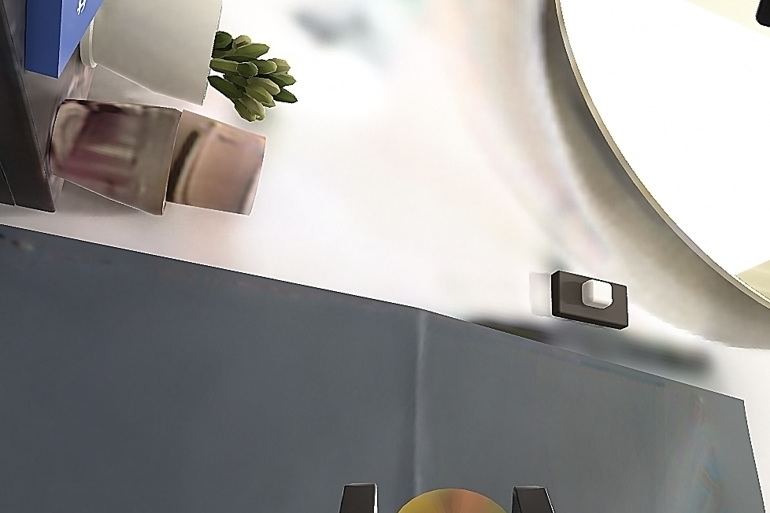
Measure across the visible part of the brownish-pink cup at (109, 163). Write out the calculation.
Physical size: about 5.5 cm
Edge pixels: (104, 197), (120, 102)
Apparent size = sqrt((120 - 104)^2 + (197 - 102)^2) = 96 px
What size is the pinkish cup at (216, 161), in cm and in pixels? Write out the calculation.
Physical size: about 5.3 cm
Edge pixels: (208, 208), (224, 122)
Apparent size = sqrt((224 - 208)^2 + (208 - 122)^2) = 87 px
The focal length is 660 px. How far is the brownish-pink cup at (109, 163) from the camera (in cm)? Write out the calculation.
Distance = focal length * physical size / apparent size = 660 * 5.5 / 96 = 37.8 cm
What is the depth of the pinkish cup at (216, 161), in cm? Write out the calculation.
Distance = focal length * physical size / apparent size = 660 * 5.3 / 87 = 40.2 cm
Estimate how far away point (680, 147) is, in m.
0.604
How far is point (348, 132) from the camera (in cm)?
52.3
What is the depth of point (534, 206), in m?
0.577
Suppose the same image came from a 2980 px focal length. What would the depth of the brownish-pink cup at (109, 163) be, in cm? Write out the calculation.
Distance = focal length * physical size / apparent size = 2980 * 5.5 / 96 = 170.7 cm
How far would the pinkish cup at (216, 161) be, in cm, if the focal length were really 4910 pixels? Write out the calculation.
Distance = focal length * physical size / apparent size = 4910 * 5.3 / 87 = 299.1 cm
